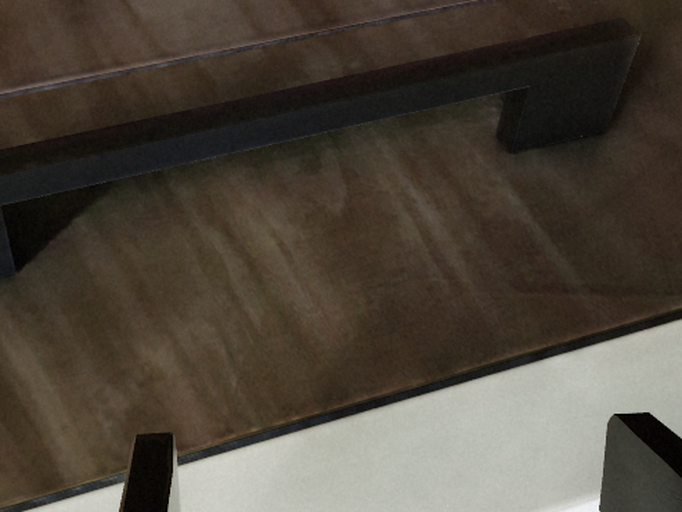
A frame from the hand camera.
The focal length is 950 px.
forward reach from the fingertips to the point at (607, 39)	12.0 cm
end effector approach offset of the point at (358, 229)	10.4 cm
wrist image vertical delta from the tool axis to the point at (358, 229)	up: 2.1 cm
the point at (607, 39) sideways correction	right: 8.3 cm
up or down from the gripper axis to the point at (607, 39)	up
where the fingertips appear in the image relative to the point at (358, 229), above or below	below
